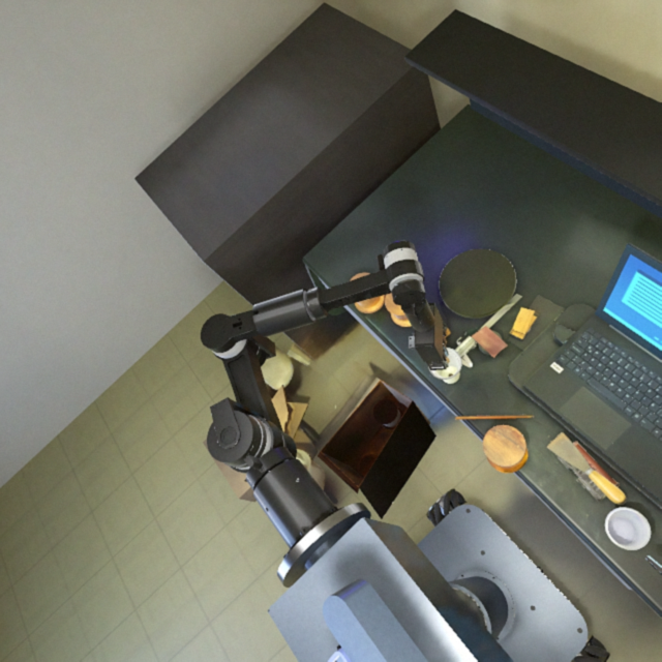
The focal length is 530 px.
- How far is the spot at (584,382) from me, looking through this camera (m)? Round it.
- Roughly 1.2 metres.
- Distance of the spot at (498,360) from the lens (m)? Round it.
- Roughly 1.3 metres.
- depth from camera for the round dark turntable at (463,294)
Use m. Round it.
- Roughly 1.4 metres.
